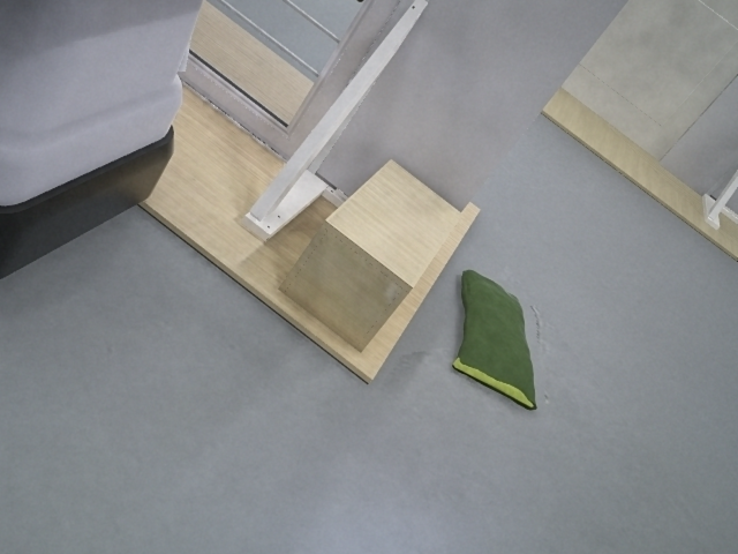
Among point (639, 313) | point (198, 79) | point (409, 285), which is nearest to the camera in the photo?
point (409, 285)

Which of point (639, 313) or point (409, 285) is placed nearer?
point (409, 285)

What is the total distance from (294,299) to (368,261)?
0.221 m

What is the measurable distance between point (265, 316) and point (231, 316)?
97mm

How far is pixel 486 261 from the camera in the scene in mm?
2878

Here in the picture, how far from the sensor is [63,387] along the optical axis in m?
1.555

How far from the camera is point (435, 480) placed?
75.94 inches

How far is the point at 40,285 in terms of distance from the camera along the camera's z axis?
1703mm

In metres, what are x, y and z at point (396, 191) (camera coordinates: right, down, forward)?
(0.071, -0.224, 2.291)

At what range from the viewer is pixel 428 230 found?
2.228m

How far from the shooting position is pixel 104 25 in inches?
57.43

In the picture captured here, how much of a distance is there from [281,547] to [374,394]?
21.33 inches

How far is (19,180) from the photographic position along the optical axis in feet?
4.816

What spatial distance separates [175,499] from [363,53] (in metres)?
1.343

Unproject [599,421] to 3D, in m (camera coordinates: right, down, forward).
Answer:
(0.659, 0.414, 2.518)

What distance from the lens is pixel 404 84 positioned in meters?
2.365

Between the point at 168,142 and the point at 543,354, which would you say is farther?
the point at 543,354

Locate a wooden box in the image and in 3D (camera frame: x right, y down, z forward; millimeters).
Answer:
(386, 212), at (44, -158, 2171)
